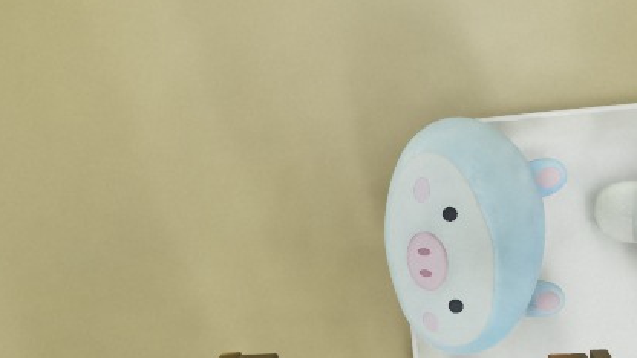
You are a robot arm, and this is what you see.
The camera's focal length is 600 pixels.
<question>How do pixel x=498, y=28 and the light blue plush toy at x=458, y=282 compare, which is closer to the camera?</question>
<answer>The light blue plush toy at x=458, y=282</answer>
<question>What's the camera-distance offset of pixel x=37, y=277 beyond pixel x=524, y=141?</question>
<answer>About 7.8 cm</answer>
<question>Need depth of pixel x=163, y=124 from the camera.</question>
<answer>About 33.6 cm</answer>
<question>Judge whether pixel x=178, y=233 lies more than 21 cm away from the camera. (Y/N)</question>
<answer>Y</answer>
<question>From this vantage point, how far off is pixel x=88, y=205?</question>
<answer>About 35.2 cm</answer>
